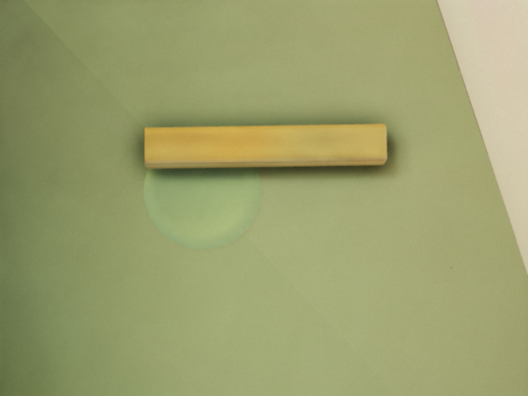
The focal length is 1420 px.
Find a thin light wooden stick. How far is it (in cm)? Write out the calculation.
Pixel: (296, 142)
Edge pixels: (143, 148), (386, 144)
Apparent span = √((386 − 143)² + (148 − 144)²) = 243 px
Real span ≈ 6.9 cm
Depth = focal length × real span ÷ apparent span = 1420 × 6.9 ÷ 243 = 40.3 cm
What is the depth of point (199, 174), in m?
0.411
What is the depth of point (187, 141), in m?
0.402
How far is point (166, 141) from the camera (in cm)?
40.2
